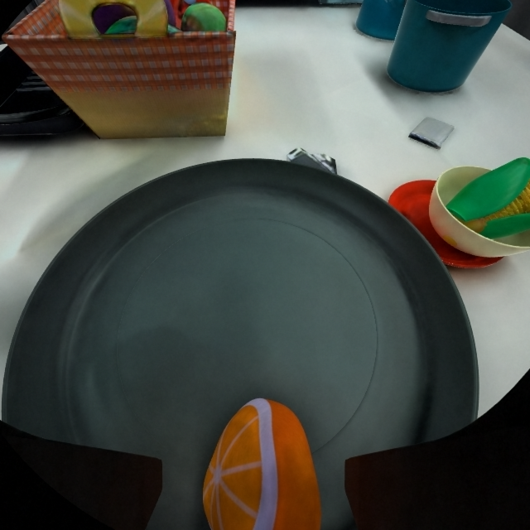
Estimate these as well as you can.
Tool tip moves 10 inches along its heading. Still short of the checkered basket near (118,103) afterwards?
Answer:
no
gap between jaw tips and the surface at (17,356)? No need to be exact.
Answer:
5 inches
Relative to the gripper's current aim, how far over and up or down is the checkered basket near (118,103)? No need to be exact.
Answer:
left: 6 inches, up: 9 inches
What's the offset between my fingertips and the surface at (527,140), per axis of my own frame? No need to be exact.
Answer:
right: 12 inches, up: 8 inches, forward: 8 inches
